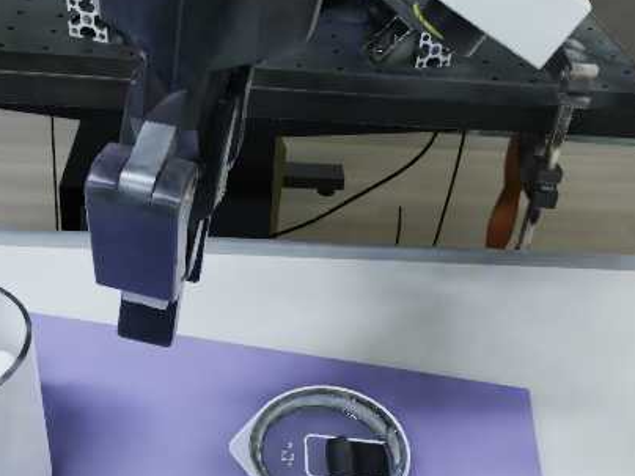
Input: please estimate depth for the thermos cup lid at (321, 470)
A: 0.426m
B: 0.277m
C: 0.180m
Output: A
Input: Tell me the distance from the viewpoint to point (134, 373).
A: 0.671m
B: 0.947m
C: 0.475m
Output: C
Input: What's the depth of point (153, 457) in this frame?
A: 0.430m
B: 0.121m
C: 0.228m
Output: A
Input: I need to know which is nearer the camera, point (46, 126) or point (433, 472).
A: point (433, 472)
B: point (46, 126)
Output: A
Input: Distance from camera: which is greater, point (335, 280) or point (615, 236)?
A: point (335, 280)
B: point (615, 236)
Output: B
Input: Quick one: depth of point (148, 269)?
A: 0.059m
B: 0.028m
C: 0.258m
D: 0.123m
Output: C
